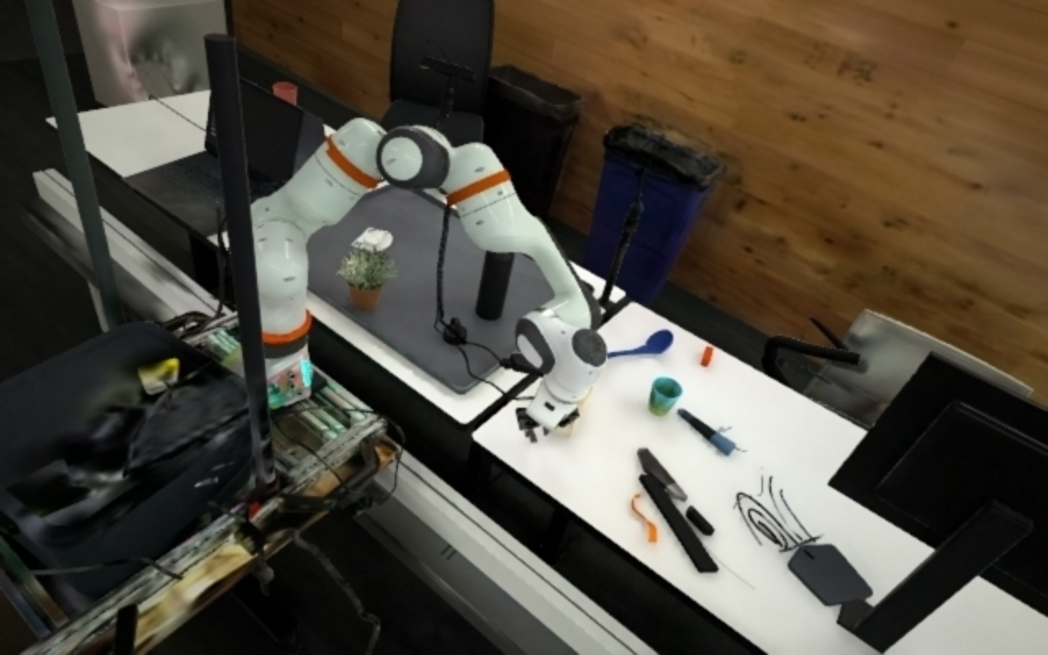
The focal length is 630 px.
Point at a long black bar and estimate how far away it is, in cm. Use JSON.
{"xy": [678, 521], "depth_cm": 130.5}
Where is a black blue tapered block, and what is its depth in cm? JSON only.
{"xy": [711, 436], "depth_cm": 150.6}
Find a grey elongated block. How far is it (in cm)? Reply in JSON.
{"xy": [664, 480], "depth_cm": 137.8}
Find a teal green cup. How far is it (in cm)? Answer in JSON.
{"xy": [667, 393], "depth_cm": 156.9}
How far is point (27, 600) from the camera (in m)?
0.98
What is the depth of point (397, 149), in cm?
102.7
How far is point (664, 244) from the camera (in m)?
3.01
